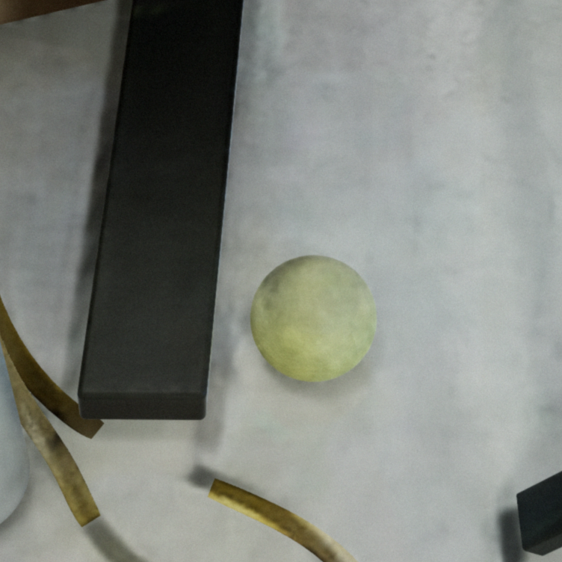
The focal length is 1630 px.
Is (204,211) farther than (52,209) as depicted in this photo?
No

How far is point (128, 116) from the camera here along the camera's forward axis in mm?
879

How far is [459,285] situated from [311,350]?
0.391ft

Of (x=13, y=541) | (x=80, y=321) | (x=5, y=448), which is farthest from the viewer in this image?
(x=80, y=321)

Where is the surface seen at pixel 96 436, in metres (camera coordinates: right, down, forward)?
(-0.094, 0.080, 0.834)

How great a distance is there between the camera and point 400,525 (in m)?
0.813

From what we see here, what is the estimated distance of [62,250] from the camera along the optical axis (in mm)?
892

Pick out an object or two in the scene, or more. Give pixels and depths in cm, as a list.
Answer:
- tennis ball [319,338]: 80.5 cm

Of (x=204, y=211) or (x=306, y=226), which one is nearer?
(x=204, y=211)

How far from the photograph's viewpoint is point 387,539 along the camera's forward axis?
80.8cm

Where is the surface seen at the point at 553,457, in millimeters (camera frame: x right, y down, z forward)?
(139, 90, 834)

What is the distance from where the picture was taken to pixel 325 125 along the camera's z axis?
3.091ft

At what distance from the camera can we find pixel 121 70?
37.76 inches

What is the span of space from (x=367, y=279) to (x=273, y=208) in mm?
69

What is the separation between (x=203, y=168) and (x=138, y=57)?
0.085 metres

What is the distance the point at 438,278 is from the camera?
0.889 metres

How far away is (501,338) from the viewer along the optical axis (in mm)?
870

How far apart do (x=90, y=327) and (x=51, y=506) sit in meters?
0.091
